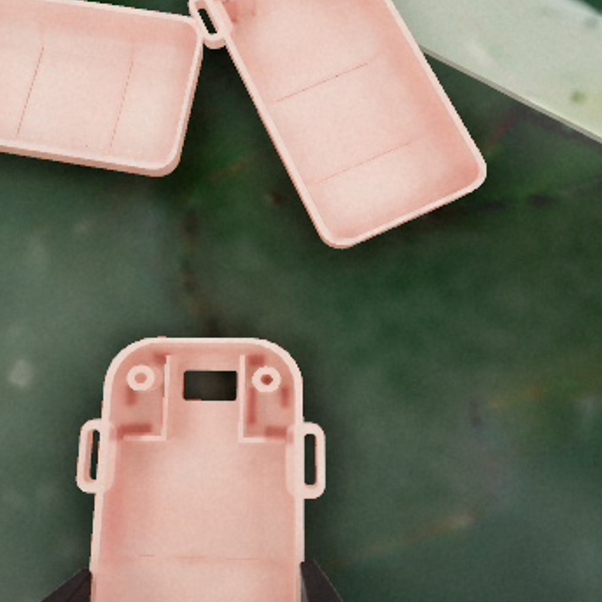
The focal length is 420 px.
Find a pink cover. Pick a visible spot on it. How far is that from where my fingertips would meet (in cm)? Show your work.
Where the fingertips would meet: at (198, 588), depth ≈ 8.6 cm
Pink cover: at (167, 455), depth ≈ 9.4 cm
Forward = object depth - fingertip depth = 9.4 - 8.6 = 0.8 cm
Right of the fingertips ≈ -0.8 cm
Down from the fingertips ≈ -2.5 cm
Distance = sqrt(forward^2 + right^2 + down^2) = sqrt(0.8^2 + (-0.8)^2 + (-2.5)^2) = 2.7 cm
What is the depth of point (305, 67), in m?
0.112
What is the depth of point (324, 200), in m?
0.105
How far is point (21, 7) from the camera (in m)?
0.109
